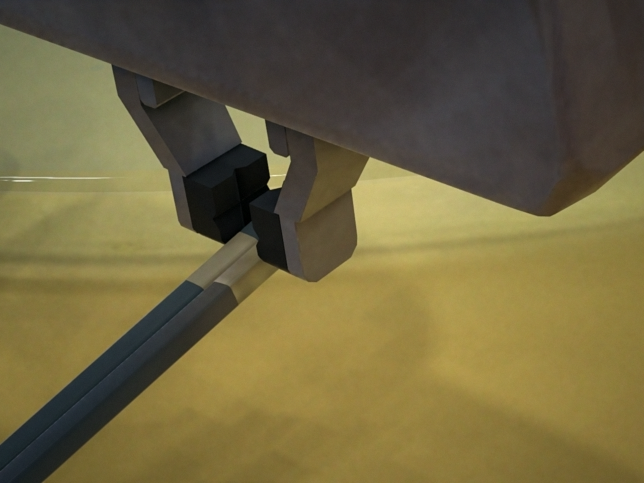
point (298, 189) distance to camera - 0.346 m
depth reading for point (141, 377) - 0.354 m
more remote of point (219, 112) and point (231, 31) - point (219, 112)
